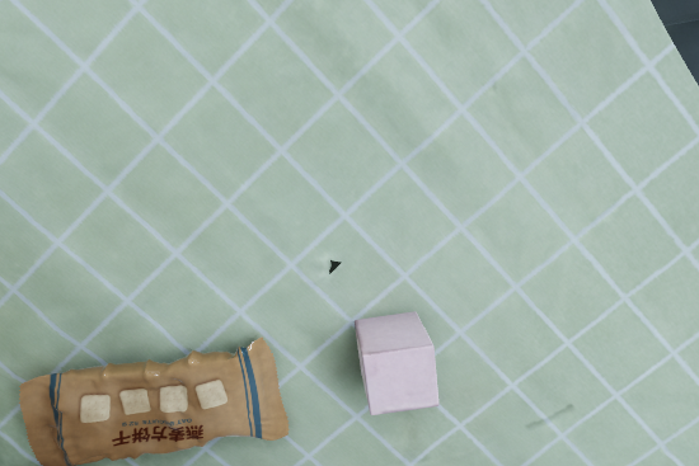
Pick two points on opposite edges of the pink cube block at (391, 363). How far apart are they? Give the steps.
Physical size ≈ 3.5 cm
Opposite edges: (361, 368), (434, 357)
Size in the image = √((434 - 361)² + (368 - 357)²) = 74 px
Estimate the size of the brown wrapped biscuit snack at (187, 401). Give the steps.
Physical size ≈ 13.9 cm
Opposite edges: (25, 428), (279, 387)
Size in the image = √((279 - 25)² + (428 - 387)²) = 257 px
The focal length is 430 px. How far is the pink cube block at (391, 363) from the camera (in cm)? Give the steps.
Distance from the camera = focal length · physical size / size in the image = 430 · 3.5 / 74 = 20.3 cm
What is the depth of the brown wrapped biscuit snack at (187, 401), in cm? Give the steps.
Distance from the camera = focal length · physical size / size in the image = 430 · 13.9 / 257 = 23.3 cm
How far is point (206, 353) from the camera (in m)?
0.24
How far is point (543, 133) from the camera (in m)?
0.22
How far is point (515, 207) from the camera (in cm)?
22.5
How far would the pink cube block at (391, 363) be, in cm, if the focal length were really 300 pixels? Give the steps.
Distance from the camera = focal length · physical size / size in the image = 300 · 3.5 / 74 = 14.2 cm
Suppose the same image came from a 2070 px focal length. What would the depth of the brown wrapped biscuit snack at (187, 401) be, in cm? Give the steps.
Distance from the camera = focal length · physical size / size in the image = 2070 · 13.9 / 257 = 112.0 cm
